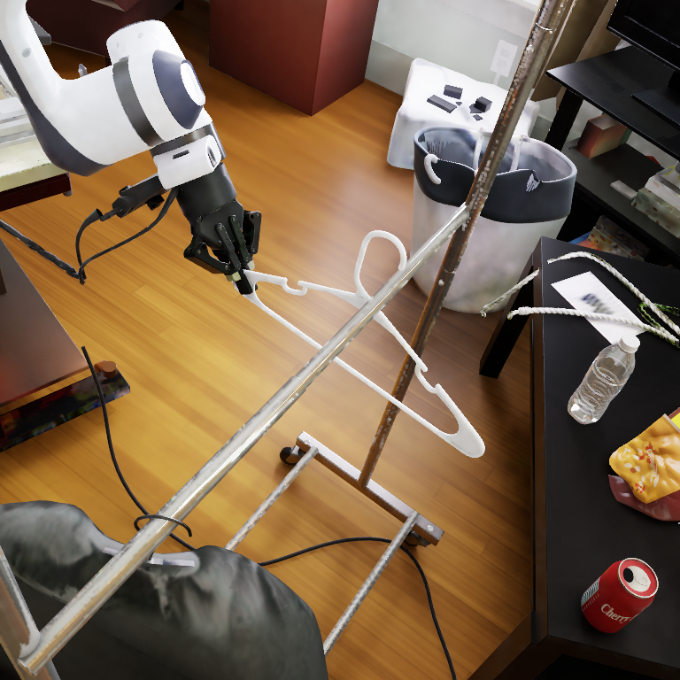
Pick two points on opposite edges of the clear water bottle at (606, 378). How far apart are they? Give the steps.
Physical span ~ 6.0 cm
Edges: (589, 367), (621, 388)
Apparent span = sqrt((621 - 589)**2 + (388 - 367)**2) = 38 px
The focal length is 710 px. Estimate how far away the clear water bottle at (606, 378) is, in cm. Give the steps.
Distance = focal length * physical span / apparent span = 710 * 6.0 / 38 = 112.1 cm
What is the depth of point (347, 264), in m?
2.109
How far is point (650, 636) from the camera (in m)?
1.029
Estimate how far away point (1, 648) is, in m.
0.752
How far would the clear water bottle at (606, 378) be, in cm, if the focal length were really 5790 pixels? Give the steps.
Distance = focal length * physical span / apparent span = 5790 * 6.0 / 38 = 914.2 cm
